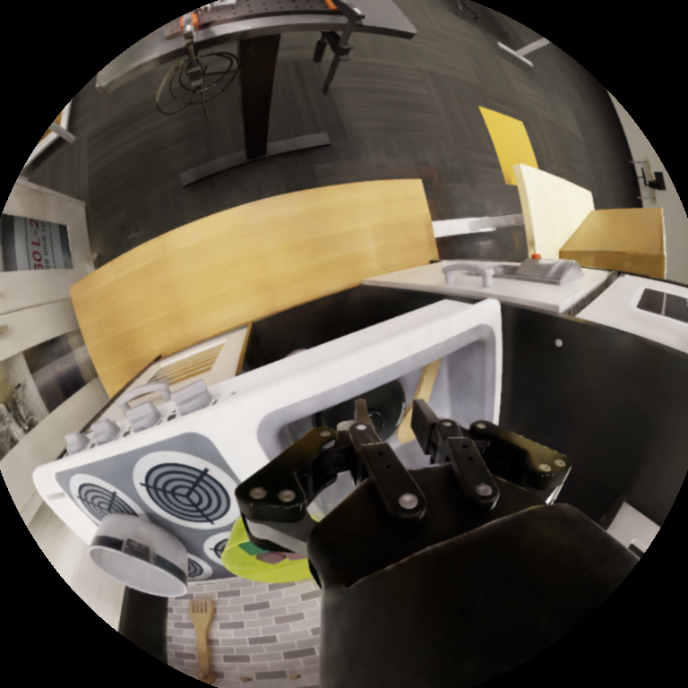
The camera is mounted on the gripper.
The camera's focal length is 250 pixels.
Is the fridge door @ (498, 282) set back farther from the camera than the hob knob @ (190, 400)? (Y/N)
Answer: Y
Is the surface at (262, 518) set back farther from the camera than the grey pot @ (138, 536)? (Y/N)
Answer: N
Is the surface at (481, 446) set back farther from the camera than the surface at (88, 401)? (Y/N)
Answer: N
